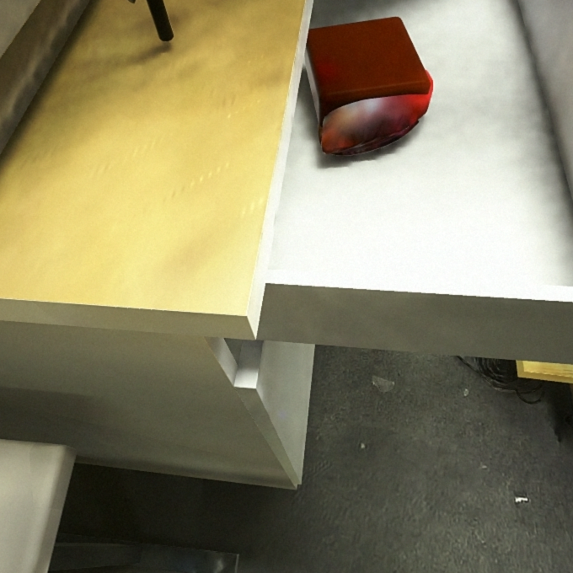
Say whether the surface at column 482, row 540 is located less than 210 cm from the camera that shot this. yep
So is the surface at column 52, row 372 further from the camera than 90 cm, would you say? nope
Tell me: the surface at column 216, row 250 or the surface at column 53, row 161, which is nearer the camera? the surface at column 216, row 250
